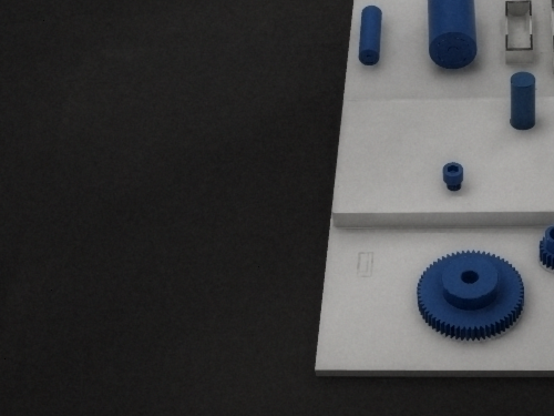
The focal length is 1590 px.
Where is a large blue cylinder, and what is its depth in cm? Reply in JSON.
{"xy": [458, 51], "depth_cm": 108.3}
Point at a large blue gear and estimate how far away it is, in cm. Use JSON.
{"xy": [455, 288], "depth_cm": 91.7}
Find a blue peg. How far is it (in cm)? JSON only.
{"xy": [523, 94], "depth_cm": 100.2}
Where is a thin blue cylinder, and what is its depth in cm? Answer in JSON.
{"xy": [370, 52], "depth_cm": 109.6}
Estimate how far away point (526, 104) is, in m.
1.008
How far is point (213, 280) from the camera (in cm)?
97.3
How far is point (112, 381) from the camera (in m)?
0.920
